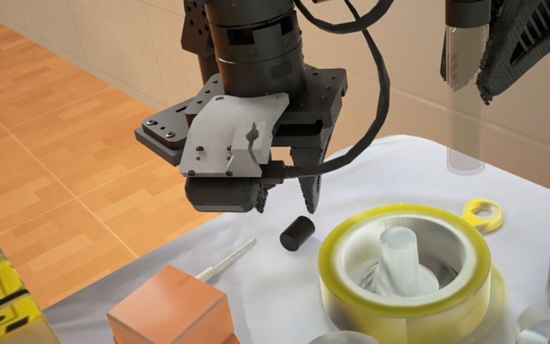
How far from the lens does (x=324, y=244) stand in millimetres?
471

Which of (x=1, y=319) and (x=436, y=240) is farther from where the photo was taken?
(x=436, y=240)

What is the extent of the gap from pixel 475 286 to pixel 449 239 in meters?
0.057

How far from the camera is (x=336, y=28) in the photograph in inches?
16.24

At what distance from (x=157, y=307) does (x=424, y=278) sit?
0.635 feet

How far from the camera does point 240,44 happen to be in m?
0.411

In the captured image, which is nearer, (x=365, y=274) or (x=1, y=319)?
(x=1, y=319)

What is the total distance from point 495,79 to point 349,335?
0.402 feet

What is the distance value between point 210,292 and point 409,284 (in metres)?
0.157

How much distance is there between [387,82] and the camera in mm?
411

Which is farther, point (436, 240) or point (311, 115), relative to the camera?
point (436, 240)

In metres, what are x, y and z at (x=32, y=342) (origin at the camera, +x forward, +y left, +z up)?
(0.298, 0.109, -0.077)

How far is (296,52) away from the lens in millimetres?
426

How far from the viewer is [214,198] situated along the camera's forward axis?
396mm

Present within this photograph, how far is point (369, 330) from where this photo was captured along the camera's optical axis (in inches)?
16.50

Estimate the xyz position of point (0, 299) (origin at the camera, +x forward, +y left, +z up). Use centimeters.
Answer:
(32.6, 13.5, -6.3)

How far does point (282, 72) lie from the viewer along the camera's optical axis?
1.386 feet
